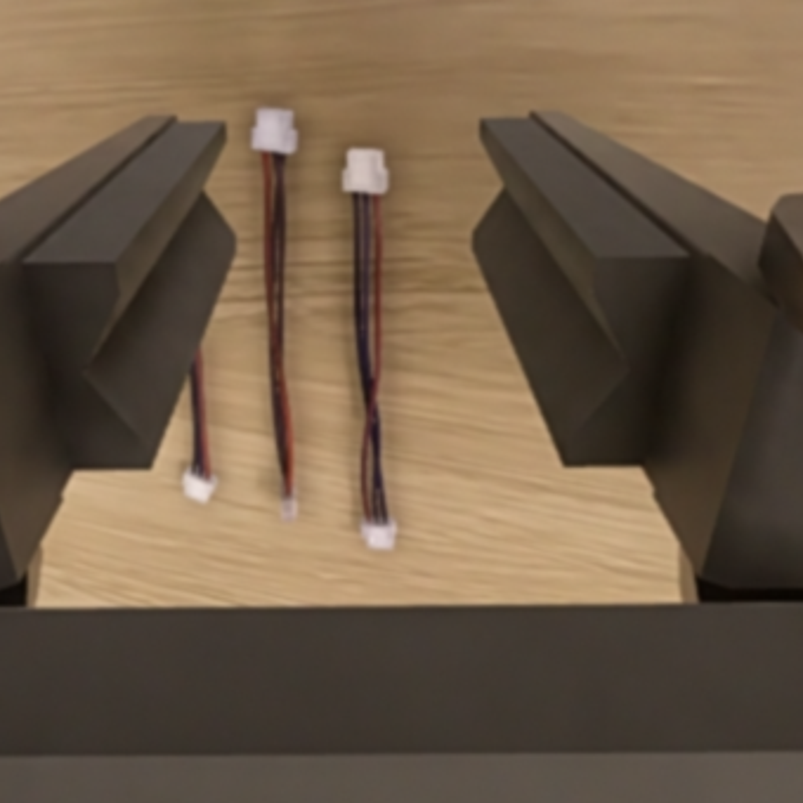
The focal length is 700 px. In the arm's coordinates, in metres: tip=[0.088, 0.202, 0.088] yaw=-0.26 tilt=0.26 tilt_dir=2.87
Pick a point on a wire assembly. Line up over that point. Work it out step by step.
Wire assembly: at (284, 138)
Spot straight below the gripper: (418, 115)
Offset right in the picture ≈ -0.031 m
Offset up in the picture ≈ -0.006 m
Picture right, in the arm's axes = (cos(yaw), sin(yaw)) = (cos(-0.26), sin(-0.26)) = (0.966, -0.257)
Picture up, in the arm's axes = (-sin(yaw), cos(yaw)) = (0.257, 0.966)
Move = offset right × picture right + offset up × picture up = -0.031 × (0.966, -0.257) + (-0.006) × (0.257, 0.966) = (-0.031, 0.002) m
Target = tip + move = (0.088, 0.202) + (-0.031, 0.002) = (0.057, 0.204) m
Distance to move = √((-0.031)² + 0.002²) = 0.031 m
Lined up before moving (within 0.02 m)? 0.031 ≥ 0.02, so no
